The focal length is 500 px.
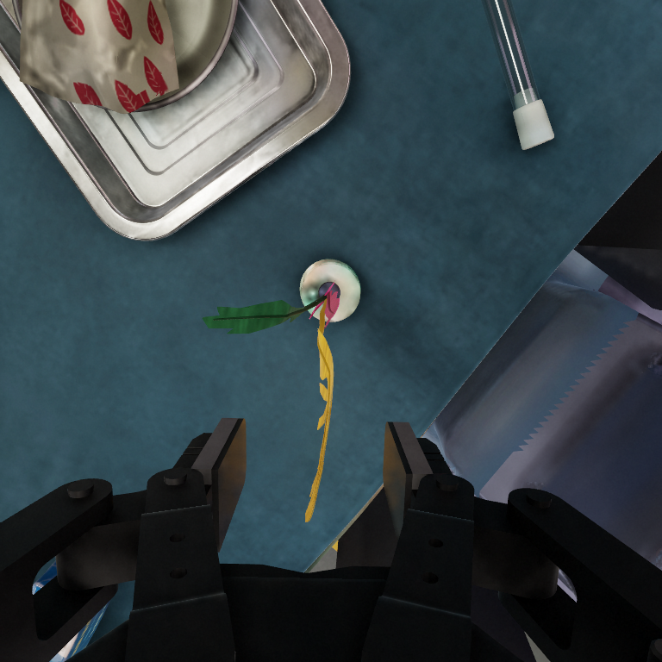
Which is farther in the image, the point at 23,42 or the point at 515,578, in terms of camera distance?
the point at 23,42

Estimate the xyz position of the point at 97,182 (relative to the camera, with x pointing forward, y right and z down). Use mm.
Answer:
(306, -144, -92)

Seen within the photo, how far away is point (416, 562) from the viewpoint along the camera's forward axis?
0.077 metres

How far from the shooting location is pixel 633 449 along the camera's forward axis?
1.357 ft

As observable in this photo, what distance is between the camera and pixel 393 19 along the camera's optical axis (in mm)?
295

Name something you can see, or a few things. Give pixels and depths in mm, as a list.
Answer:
- clear test tube (514, 40): 278 mm
- feather toy (332, 283): 309 mm

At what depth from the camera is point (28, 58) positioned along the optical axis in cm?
27.6

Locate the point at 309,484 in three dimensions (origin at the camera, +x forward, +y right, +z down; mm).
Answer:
(357, -15, 111)

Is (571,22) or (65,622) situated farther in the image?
(571,22)

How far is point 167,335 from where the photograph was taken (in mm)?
342

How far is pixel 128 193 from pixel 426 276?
0.658ft

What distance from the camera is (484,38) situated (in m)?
0.294

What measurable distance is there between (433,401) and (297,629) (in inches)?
10.93

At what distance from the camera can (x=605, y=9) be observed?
0.940ft

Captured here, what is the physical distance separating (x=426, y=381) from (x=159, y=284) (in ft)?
0.632

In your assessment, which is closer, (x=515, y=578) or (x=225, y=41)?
(x=515, y=578)

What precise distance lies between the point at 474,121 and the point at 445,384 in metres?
0.167

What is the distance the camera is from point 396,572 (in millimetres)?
75
